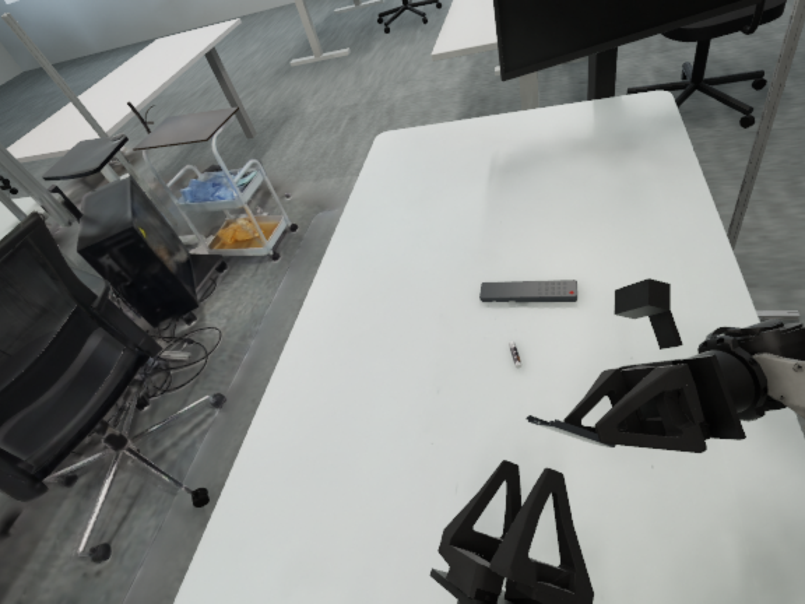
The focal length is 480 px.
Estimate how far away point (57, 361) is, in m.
1.231
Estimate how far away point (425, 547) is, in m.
0.564
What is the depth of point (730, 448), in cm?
55.2
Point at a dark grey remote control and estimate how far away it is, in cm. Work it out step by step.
Pixel: (520, 291)
Edge pixels: (479, 292), (577, 290)
Size in the image = sqrt((577 - 479)^2 + (292 - 290)^2) = 98 px
Actual size ≈ 15.1 cm
Distance = focal length * actual size / size in the image = 480 * 15.1 / 98 = 74.0 cm
